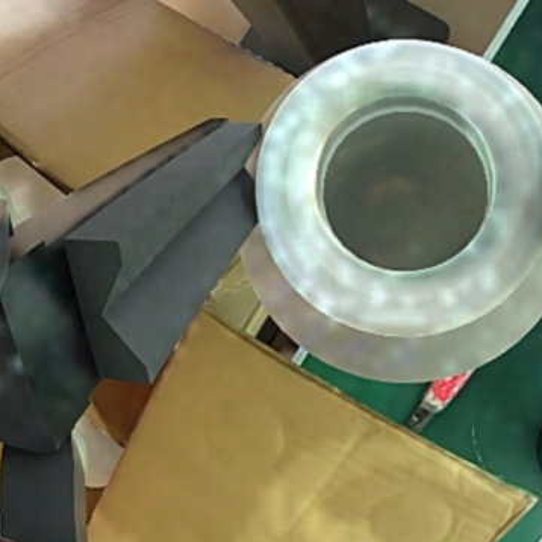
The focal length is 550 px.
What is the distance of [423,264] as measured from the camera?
239 millimetres

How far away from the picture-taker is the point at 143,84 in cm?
38.0

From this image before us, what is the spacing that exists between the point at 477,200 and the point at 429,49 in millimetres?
137

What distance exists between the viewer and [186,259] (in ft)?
0.276

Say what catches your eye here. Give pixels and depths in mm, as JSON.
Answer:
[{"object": "glass liner", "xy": [417, 191], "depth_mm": 239}]

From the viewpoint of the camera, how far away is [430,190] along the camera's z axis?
0.775 feet

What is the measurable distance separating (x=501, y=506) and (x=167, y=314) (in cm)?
27.7

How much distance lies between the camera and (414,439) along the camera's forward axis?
0.275 metres

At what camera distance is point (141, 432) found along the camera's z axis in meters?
0.312

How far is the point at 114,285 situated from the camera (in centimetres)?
6.2

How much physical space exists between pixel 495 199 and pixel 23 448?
0.086 metres

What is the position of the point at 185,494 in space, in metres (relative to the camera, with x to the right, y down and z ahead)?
(-0.056, 0.134, 0.316)

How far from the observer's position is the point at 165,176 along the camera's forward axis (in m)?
0.080

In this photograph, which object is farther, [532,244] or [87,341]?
[532,244]

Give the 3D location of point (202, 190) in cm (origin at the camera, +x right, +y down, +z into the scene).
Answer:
(-1.1, -1.2, 8.3)

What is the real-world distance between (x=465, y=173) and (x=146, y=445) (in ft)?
0.764

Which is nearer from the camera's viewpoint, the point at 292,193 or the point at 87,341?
the point at 87,341
